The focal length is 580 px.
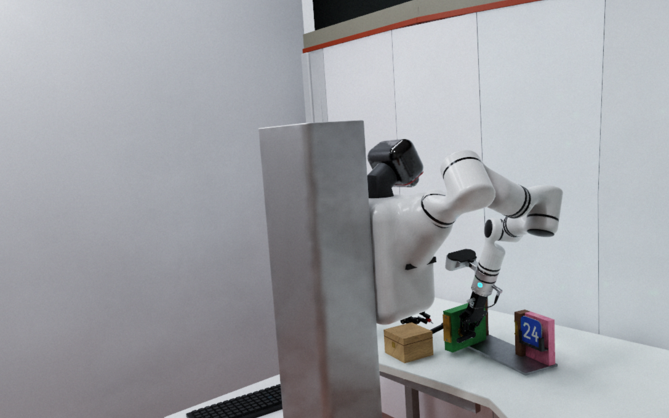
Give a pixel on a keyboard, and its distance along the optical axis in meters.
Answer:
[268, 399], 1.673 meters

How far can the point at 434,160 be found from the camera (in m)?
2.12

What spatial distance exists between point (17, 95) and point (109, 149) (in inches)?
13.52

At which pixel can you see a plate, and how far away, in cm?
(528, 329), 151.8 cm

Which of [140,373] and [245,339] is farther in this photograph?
[245,339]

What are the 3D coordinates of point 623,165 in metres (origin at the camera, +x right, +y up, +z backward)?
(0.797, 0.120, -1.594)

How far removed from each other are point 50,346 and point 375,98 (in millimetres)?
1529

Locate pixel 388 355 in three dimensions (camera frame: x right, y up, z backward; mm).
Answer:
(155, -425, -1663)

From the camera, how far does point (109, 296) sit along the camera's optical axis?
2.16 m

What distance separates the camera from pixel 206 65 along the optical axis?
2345mm

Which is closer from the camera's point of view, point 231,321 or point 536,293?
point 536,293

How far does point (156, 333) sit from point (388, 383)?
3.311 feet

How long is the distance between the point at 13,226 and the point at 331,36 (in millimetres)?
1438

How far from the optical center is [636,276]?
161.1 centimetres

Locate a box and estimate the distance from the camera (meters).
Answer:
(404, 337), 1.598 meters

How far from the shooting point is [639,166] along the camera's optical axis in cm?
156.3

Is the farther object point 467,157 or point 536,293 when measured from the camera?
point 536,293

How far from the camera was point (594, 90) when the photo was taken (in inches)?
63.98

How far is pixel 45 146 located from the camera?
78.91 inches

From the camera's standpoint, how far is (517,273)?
191.1 cm
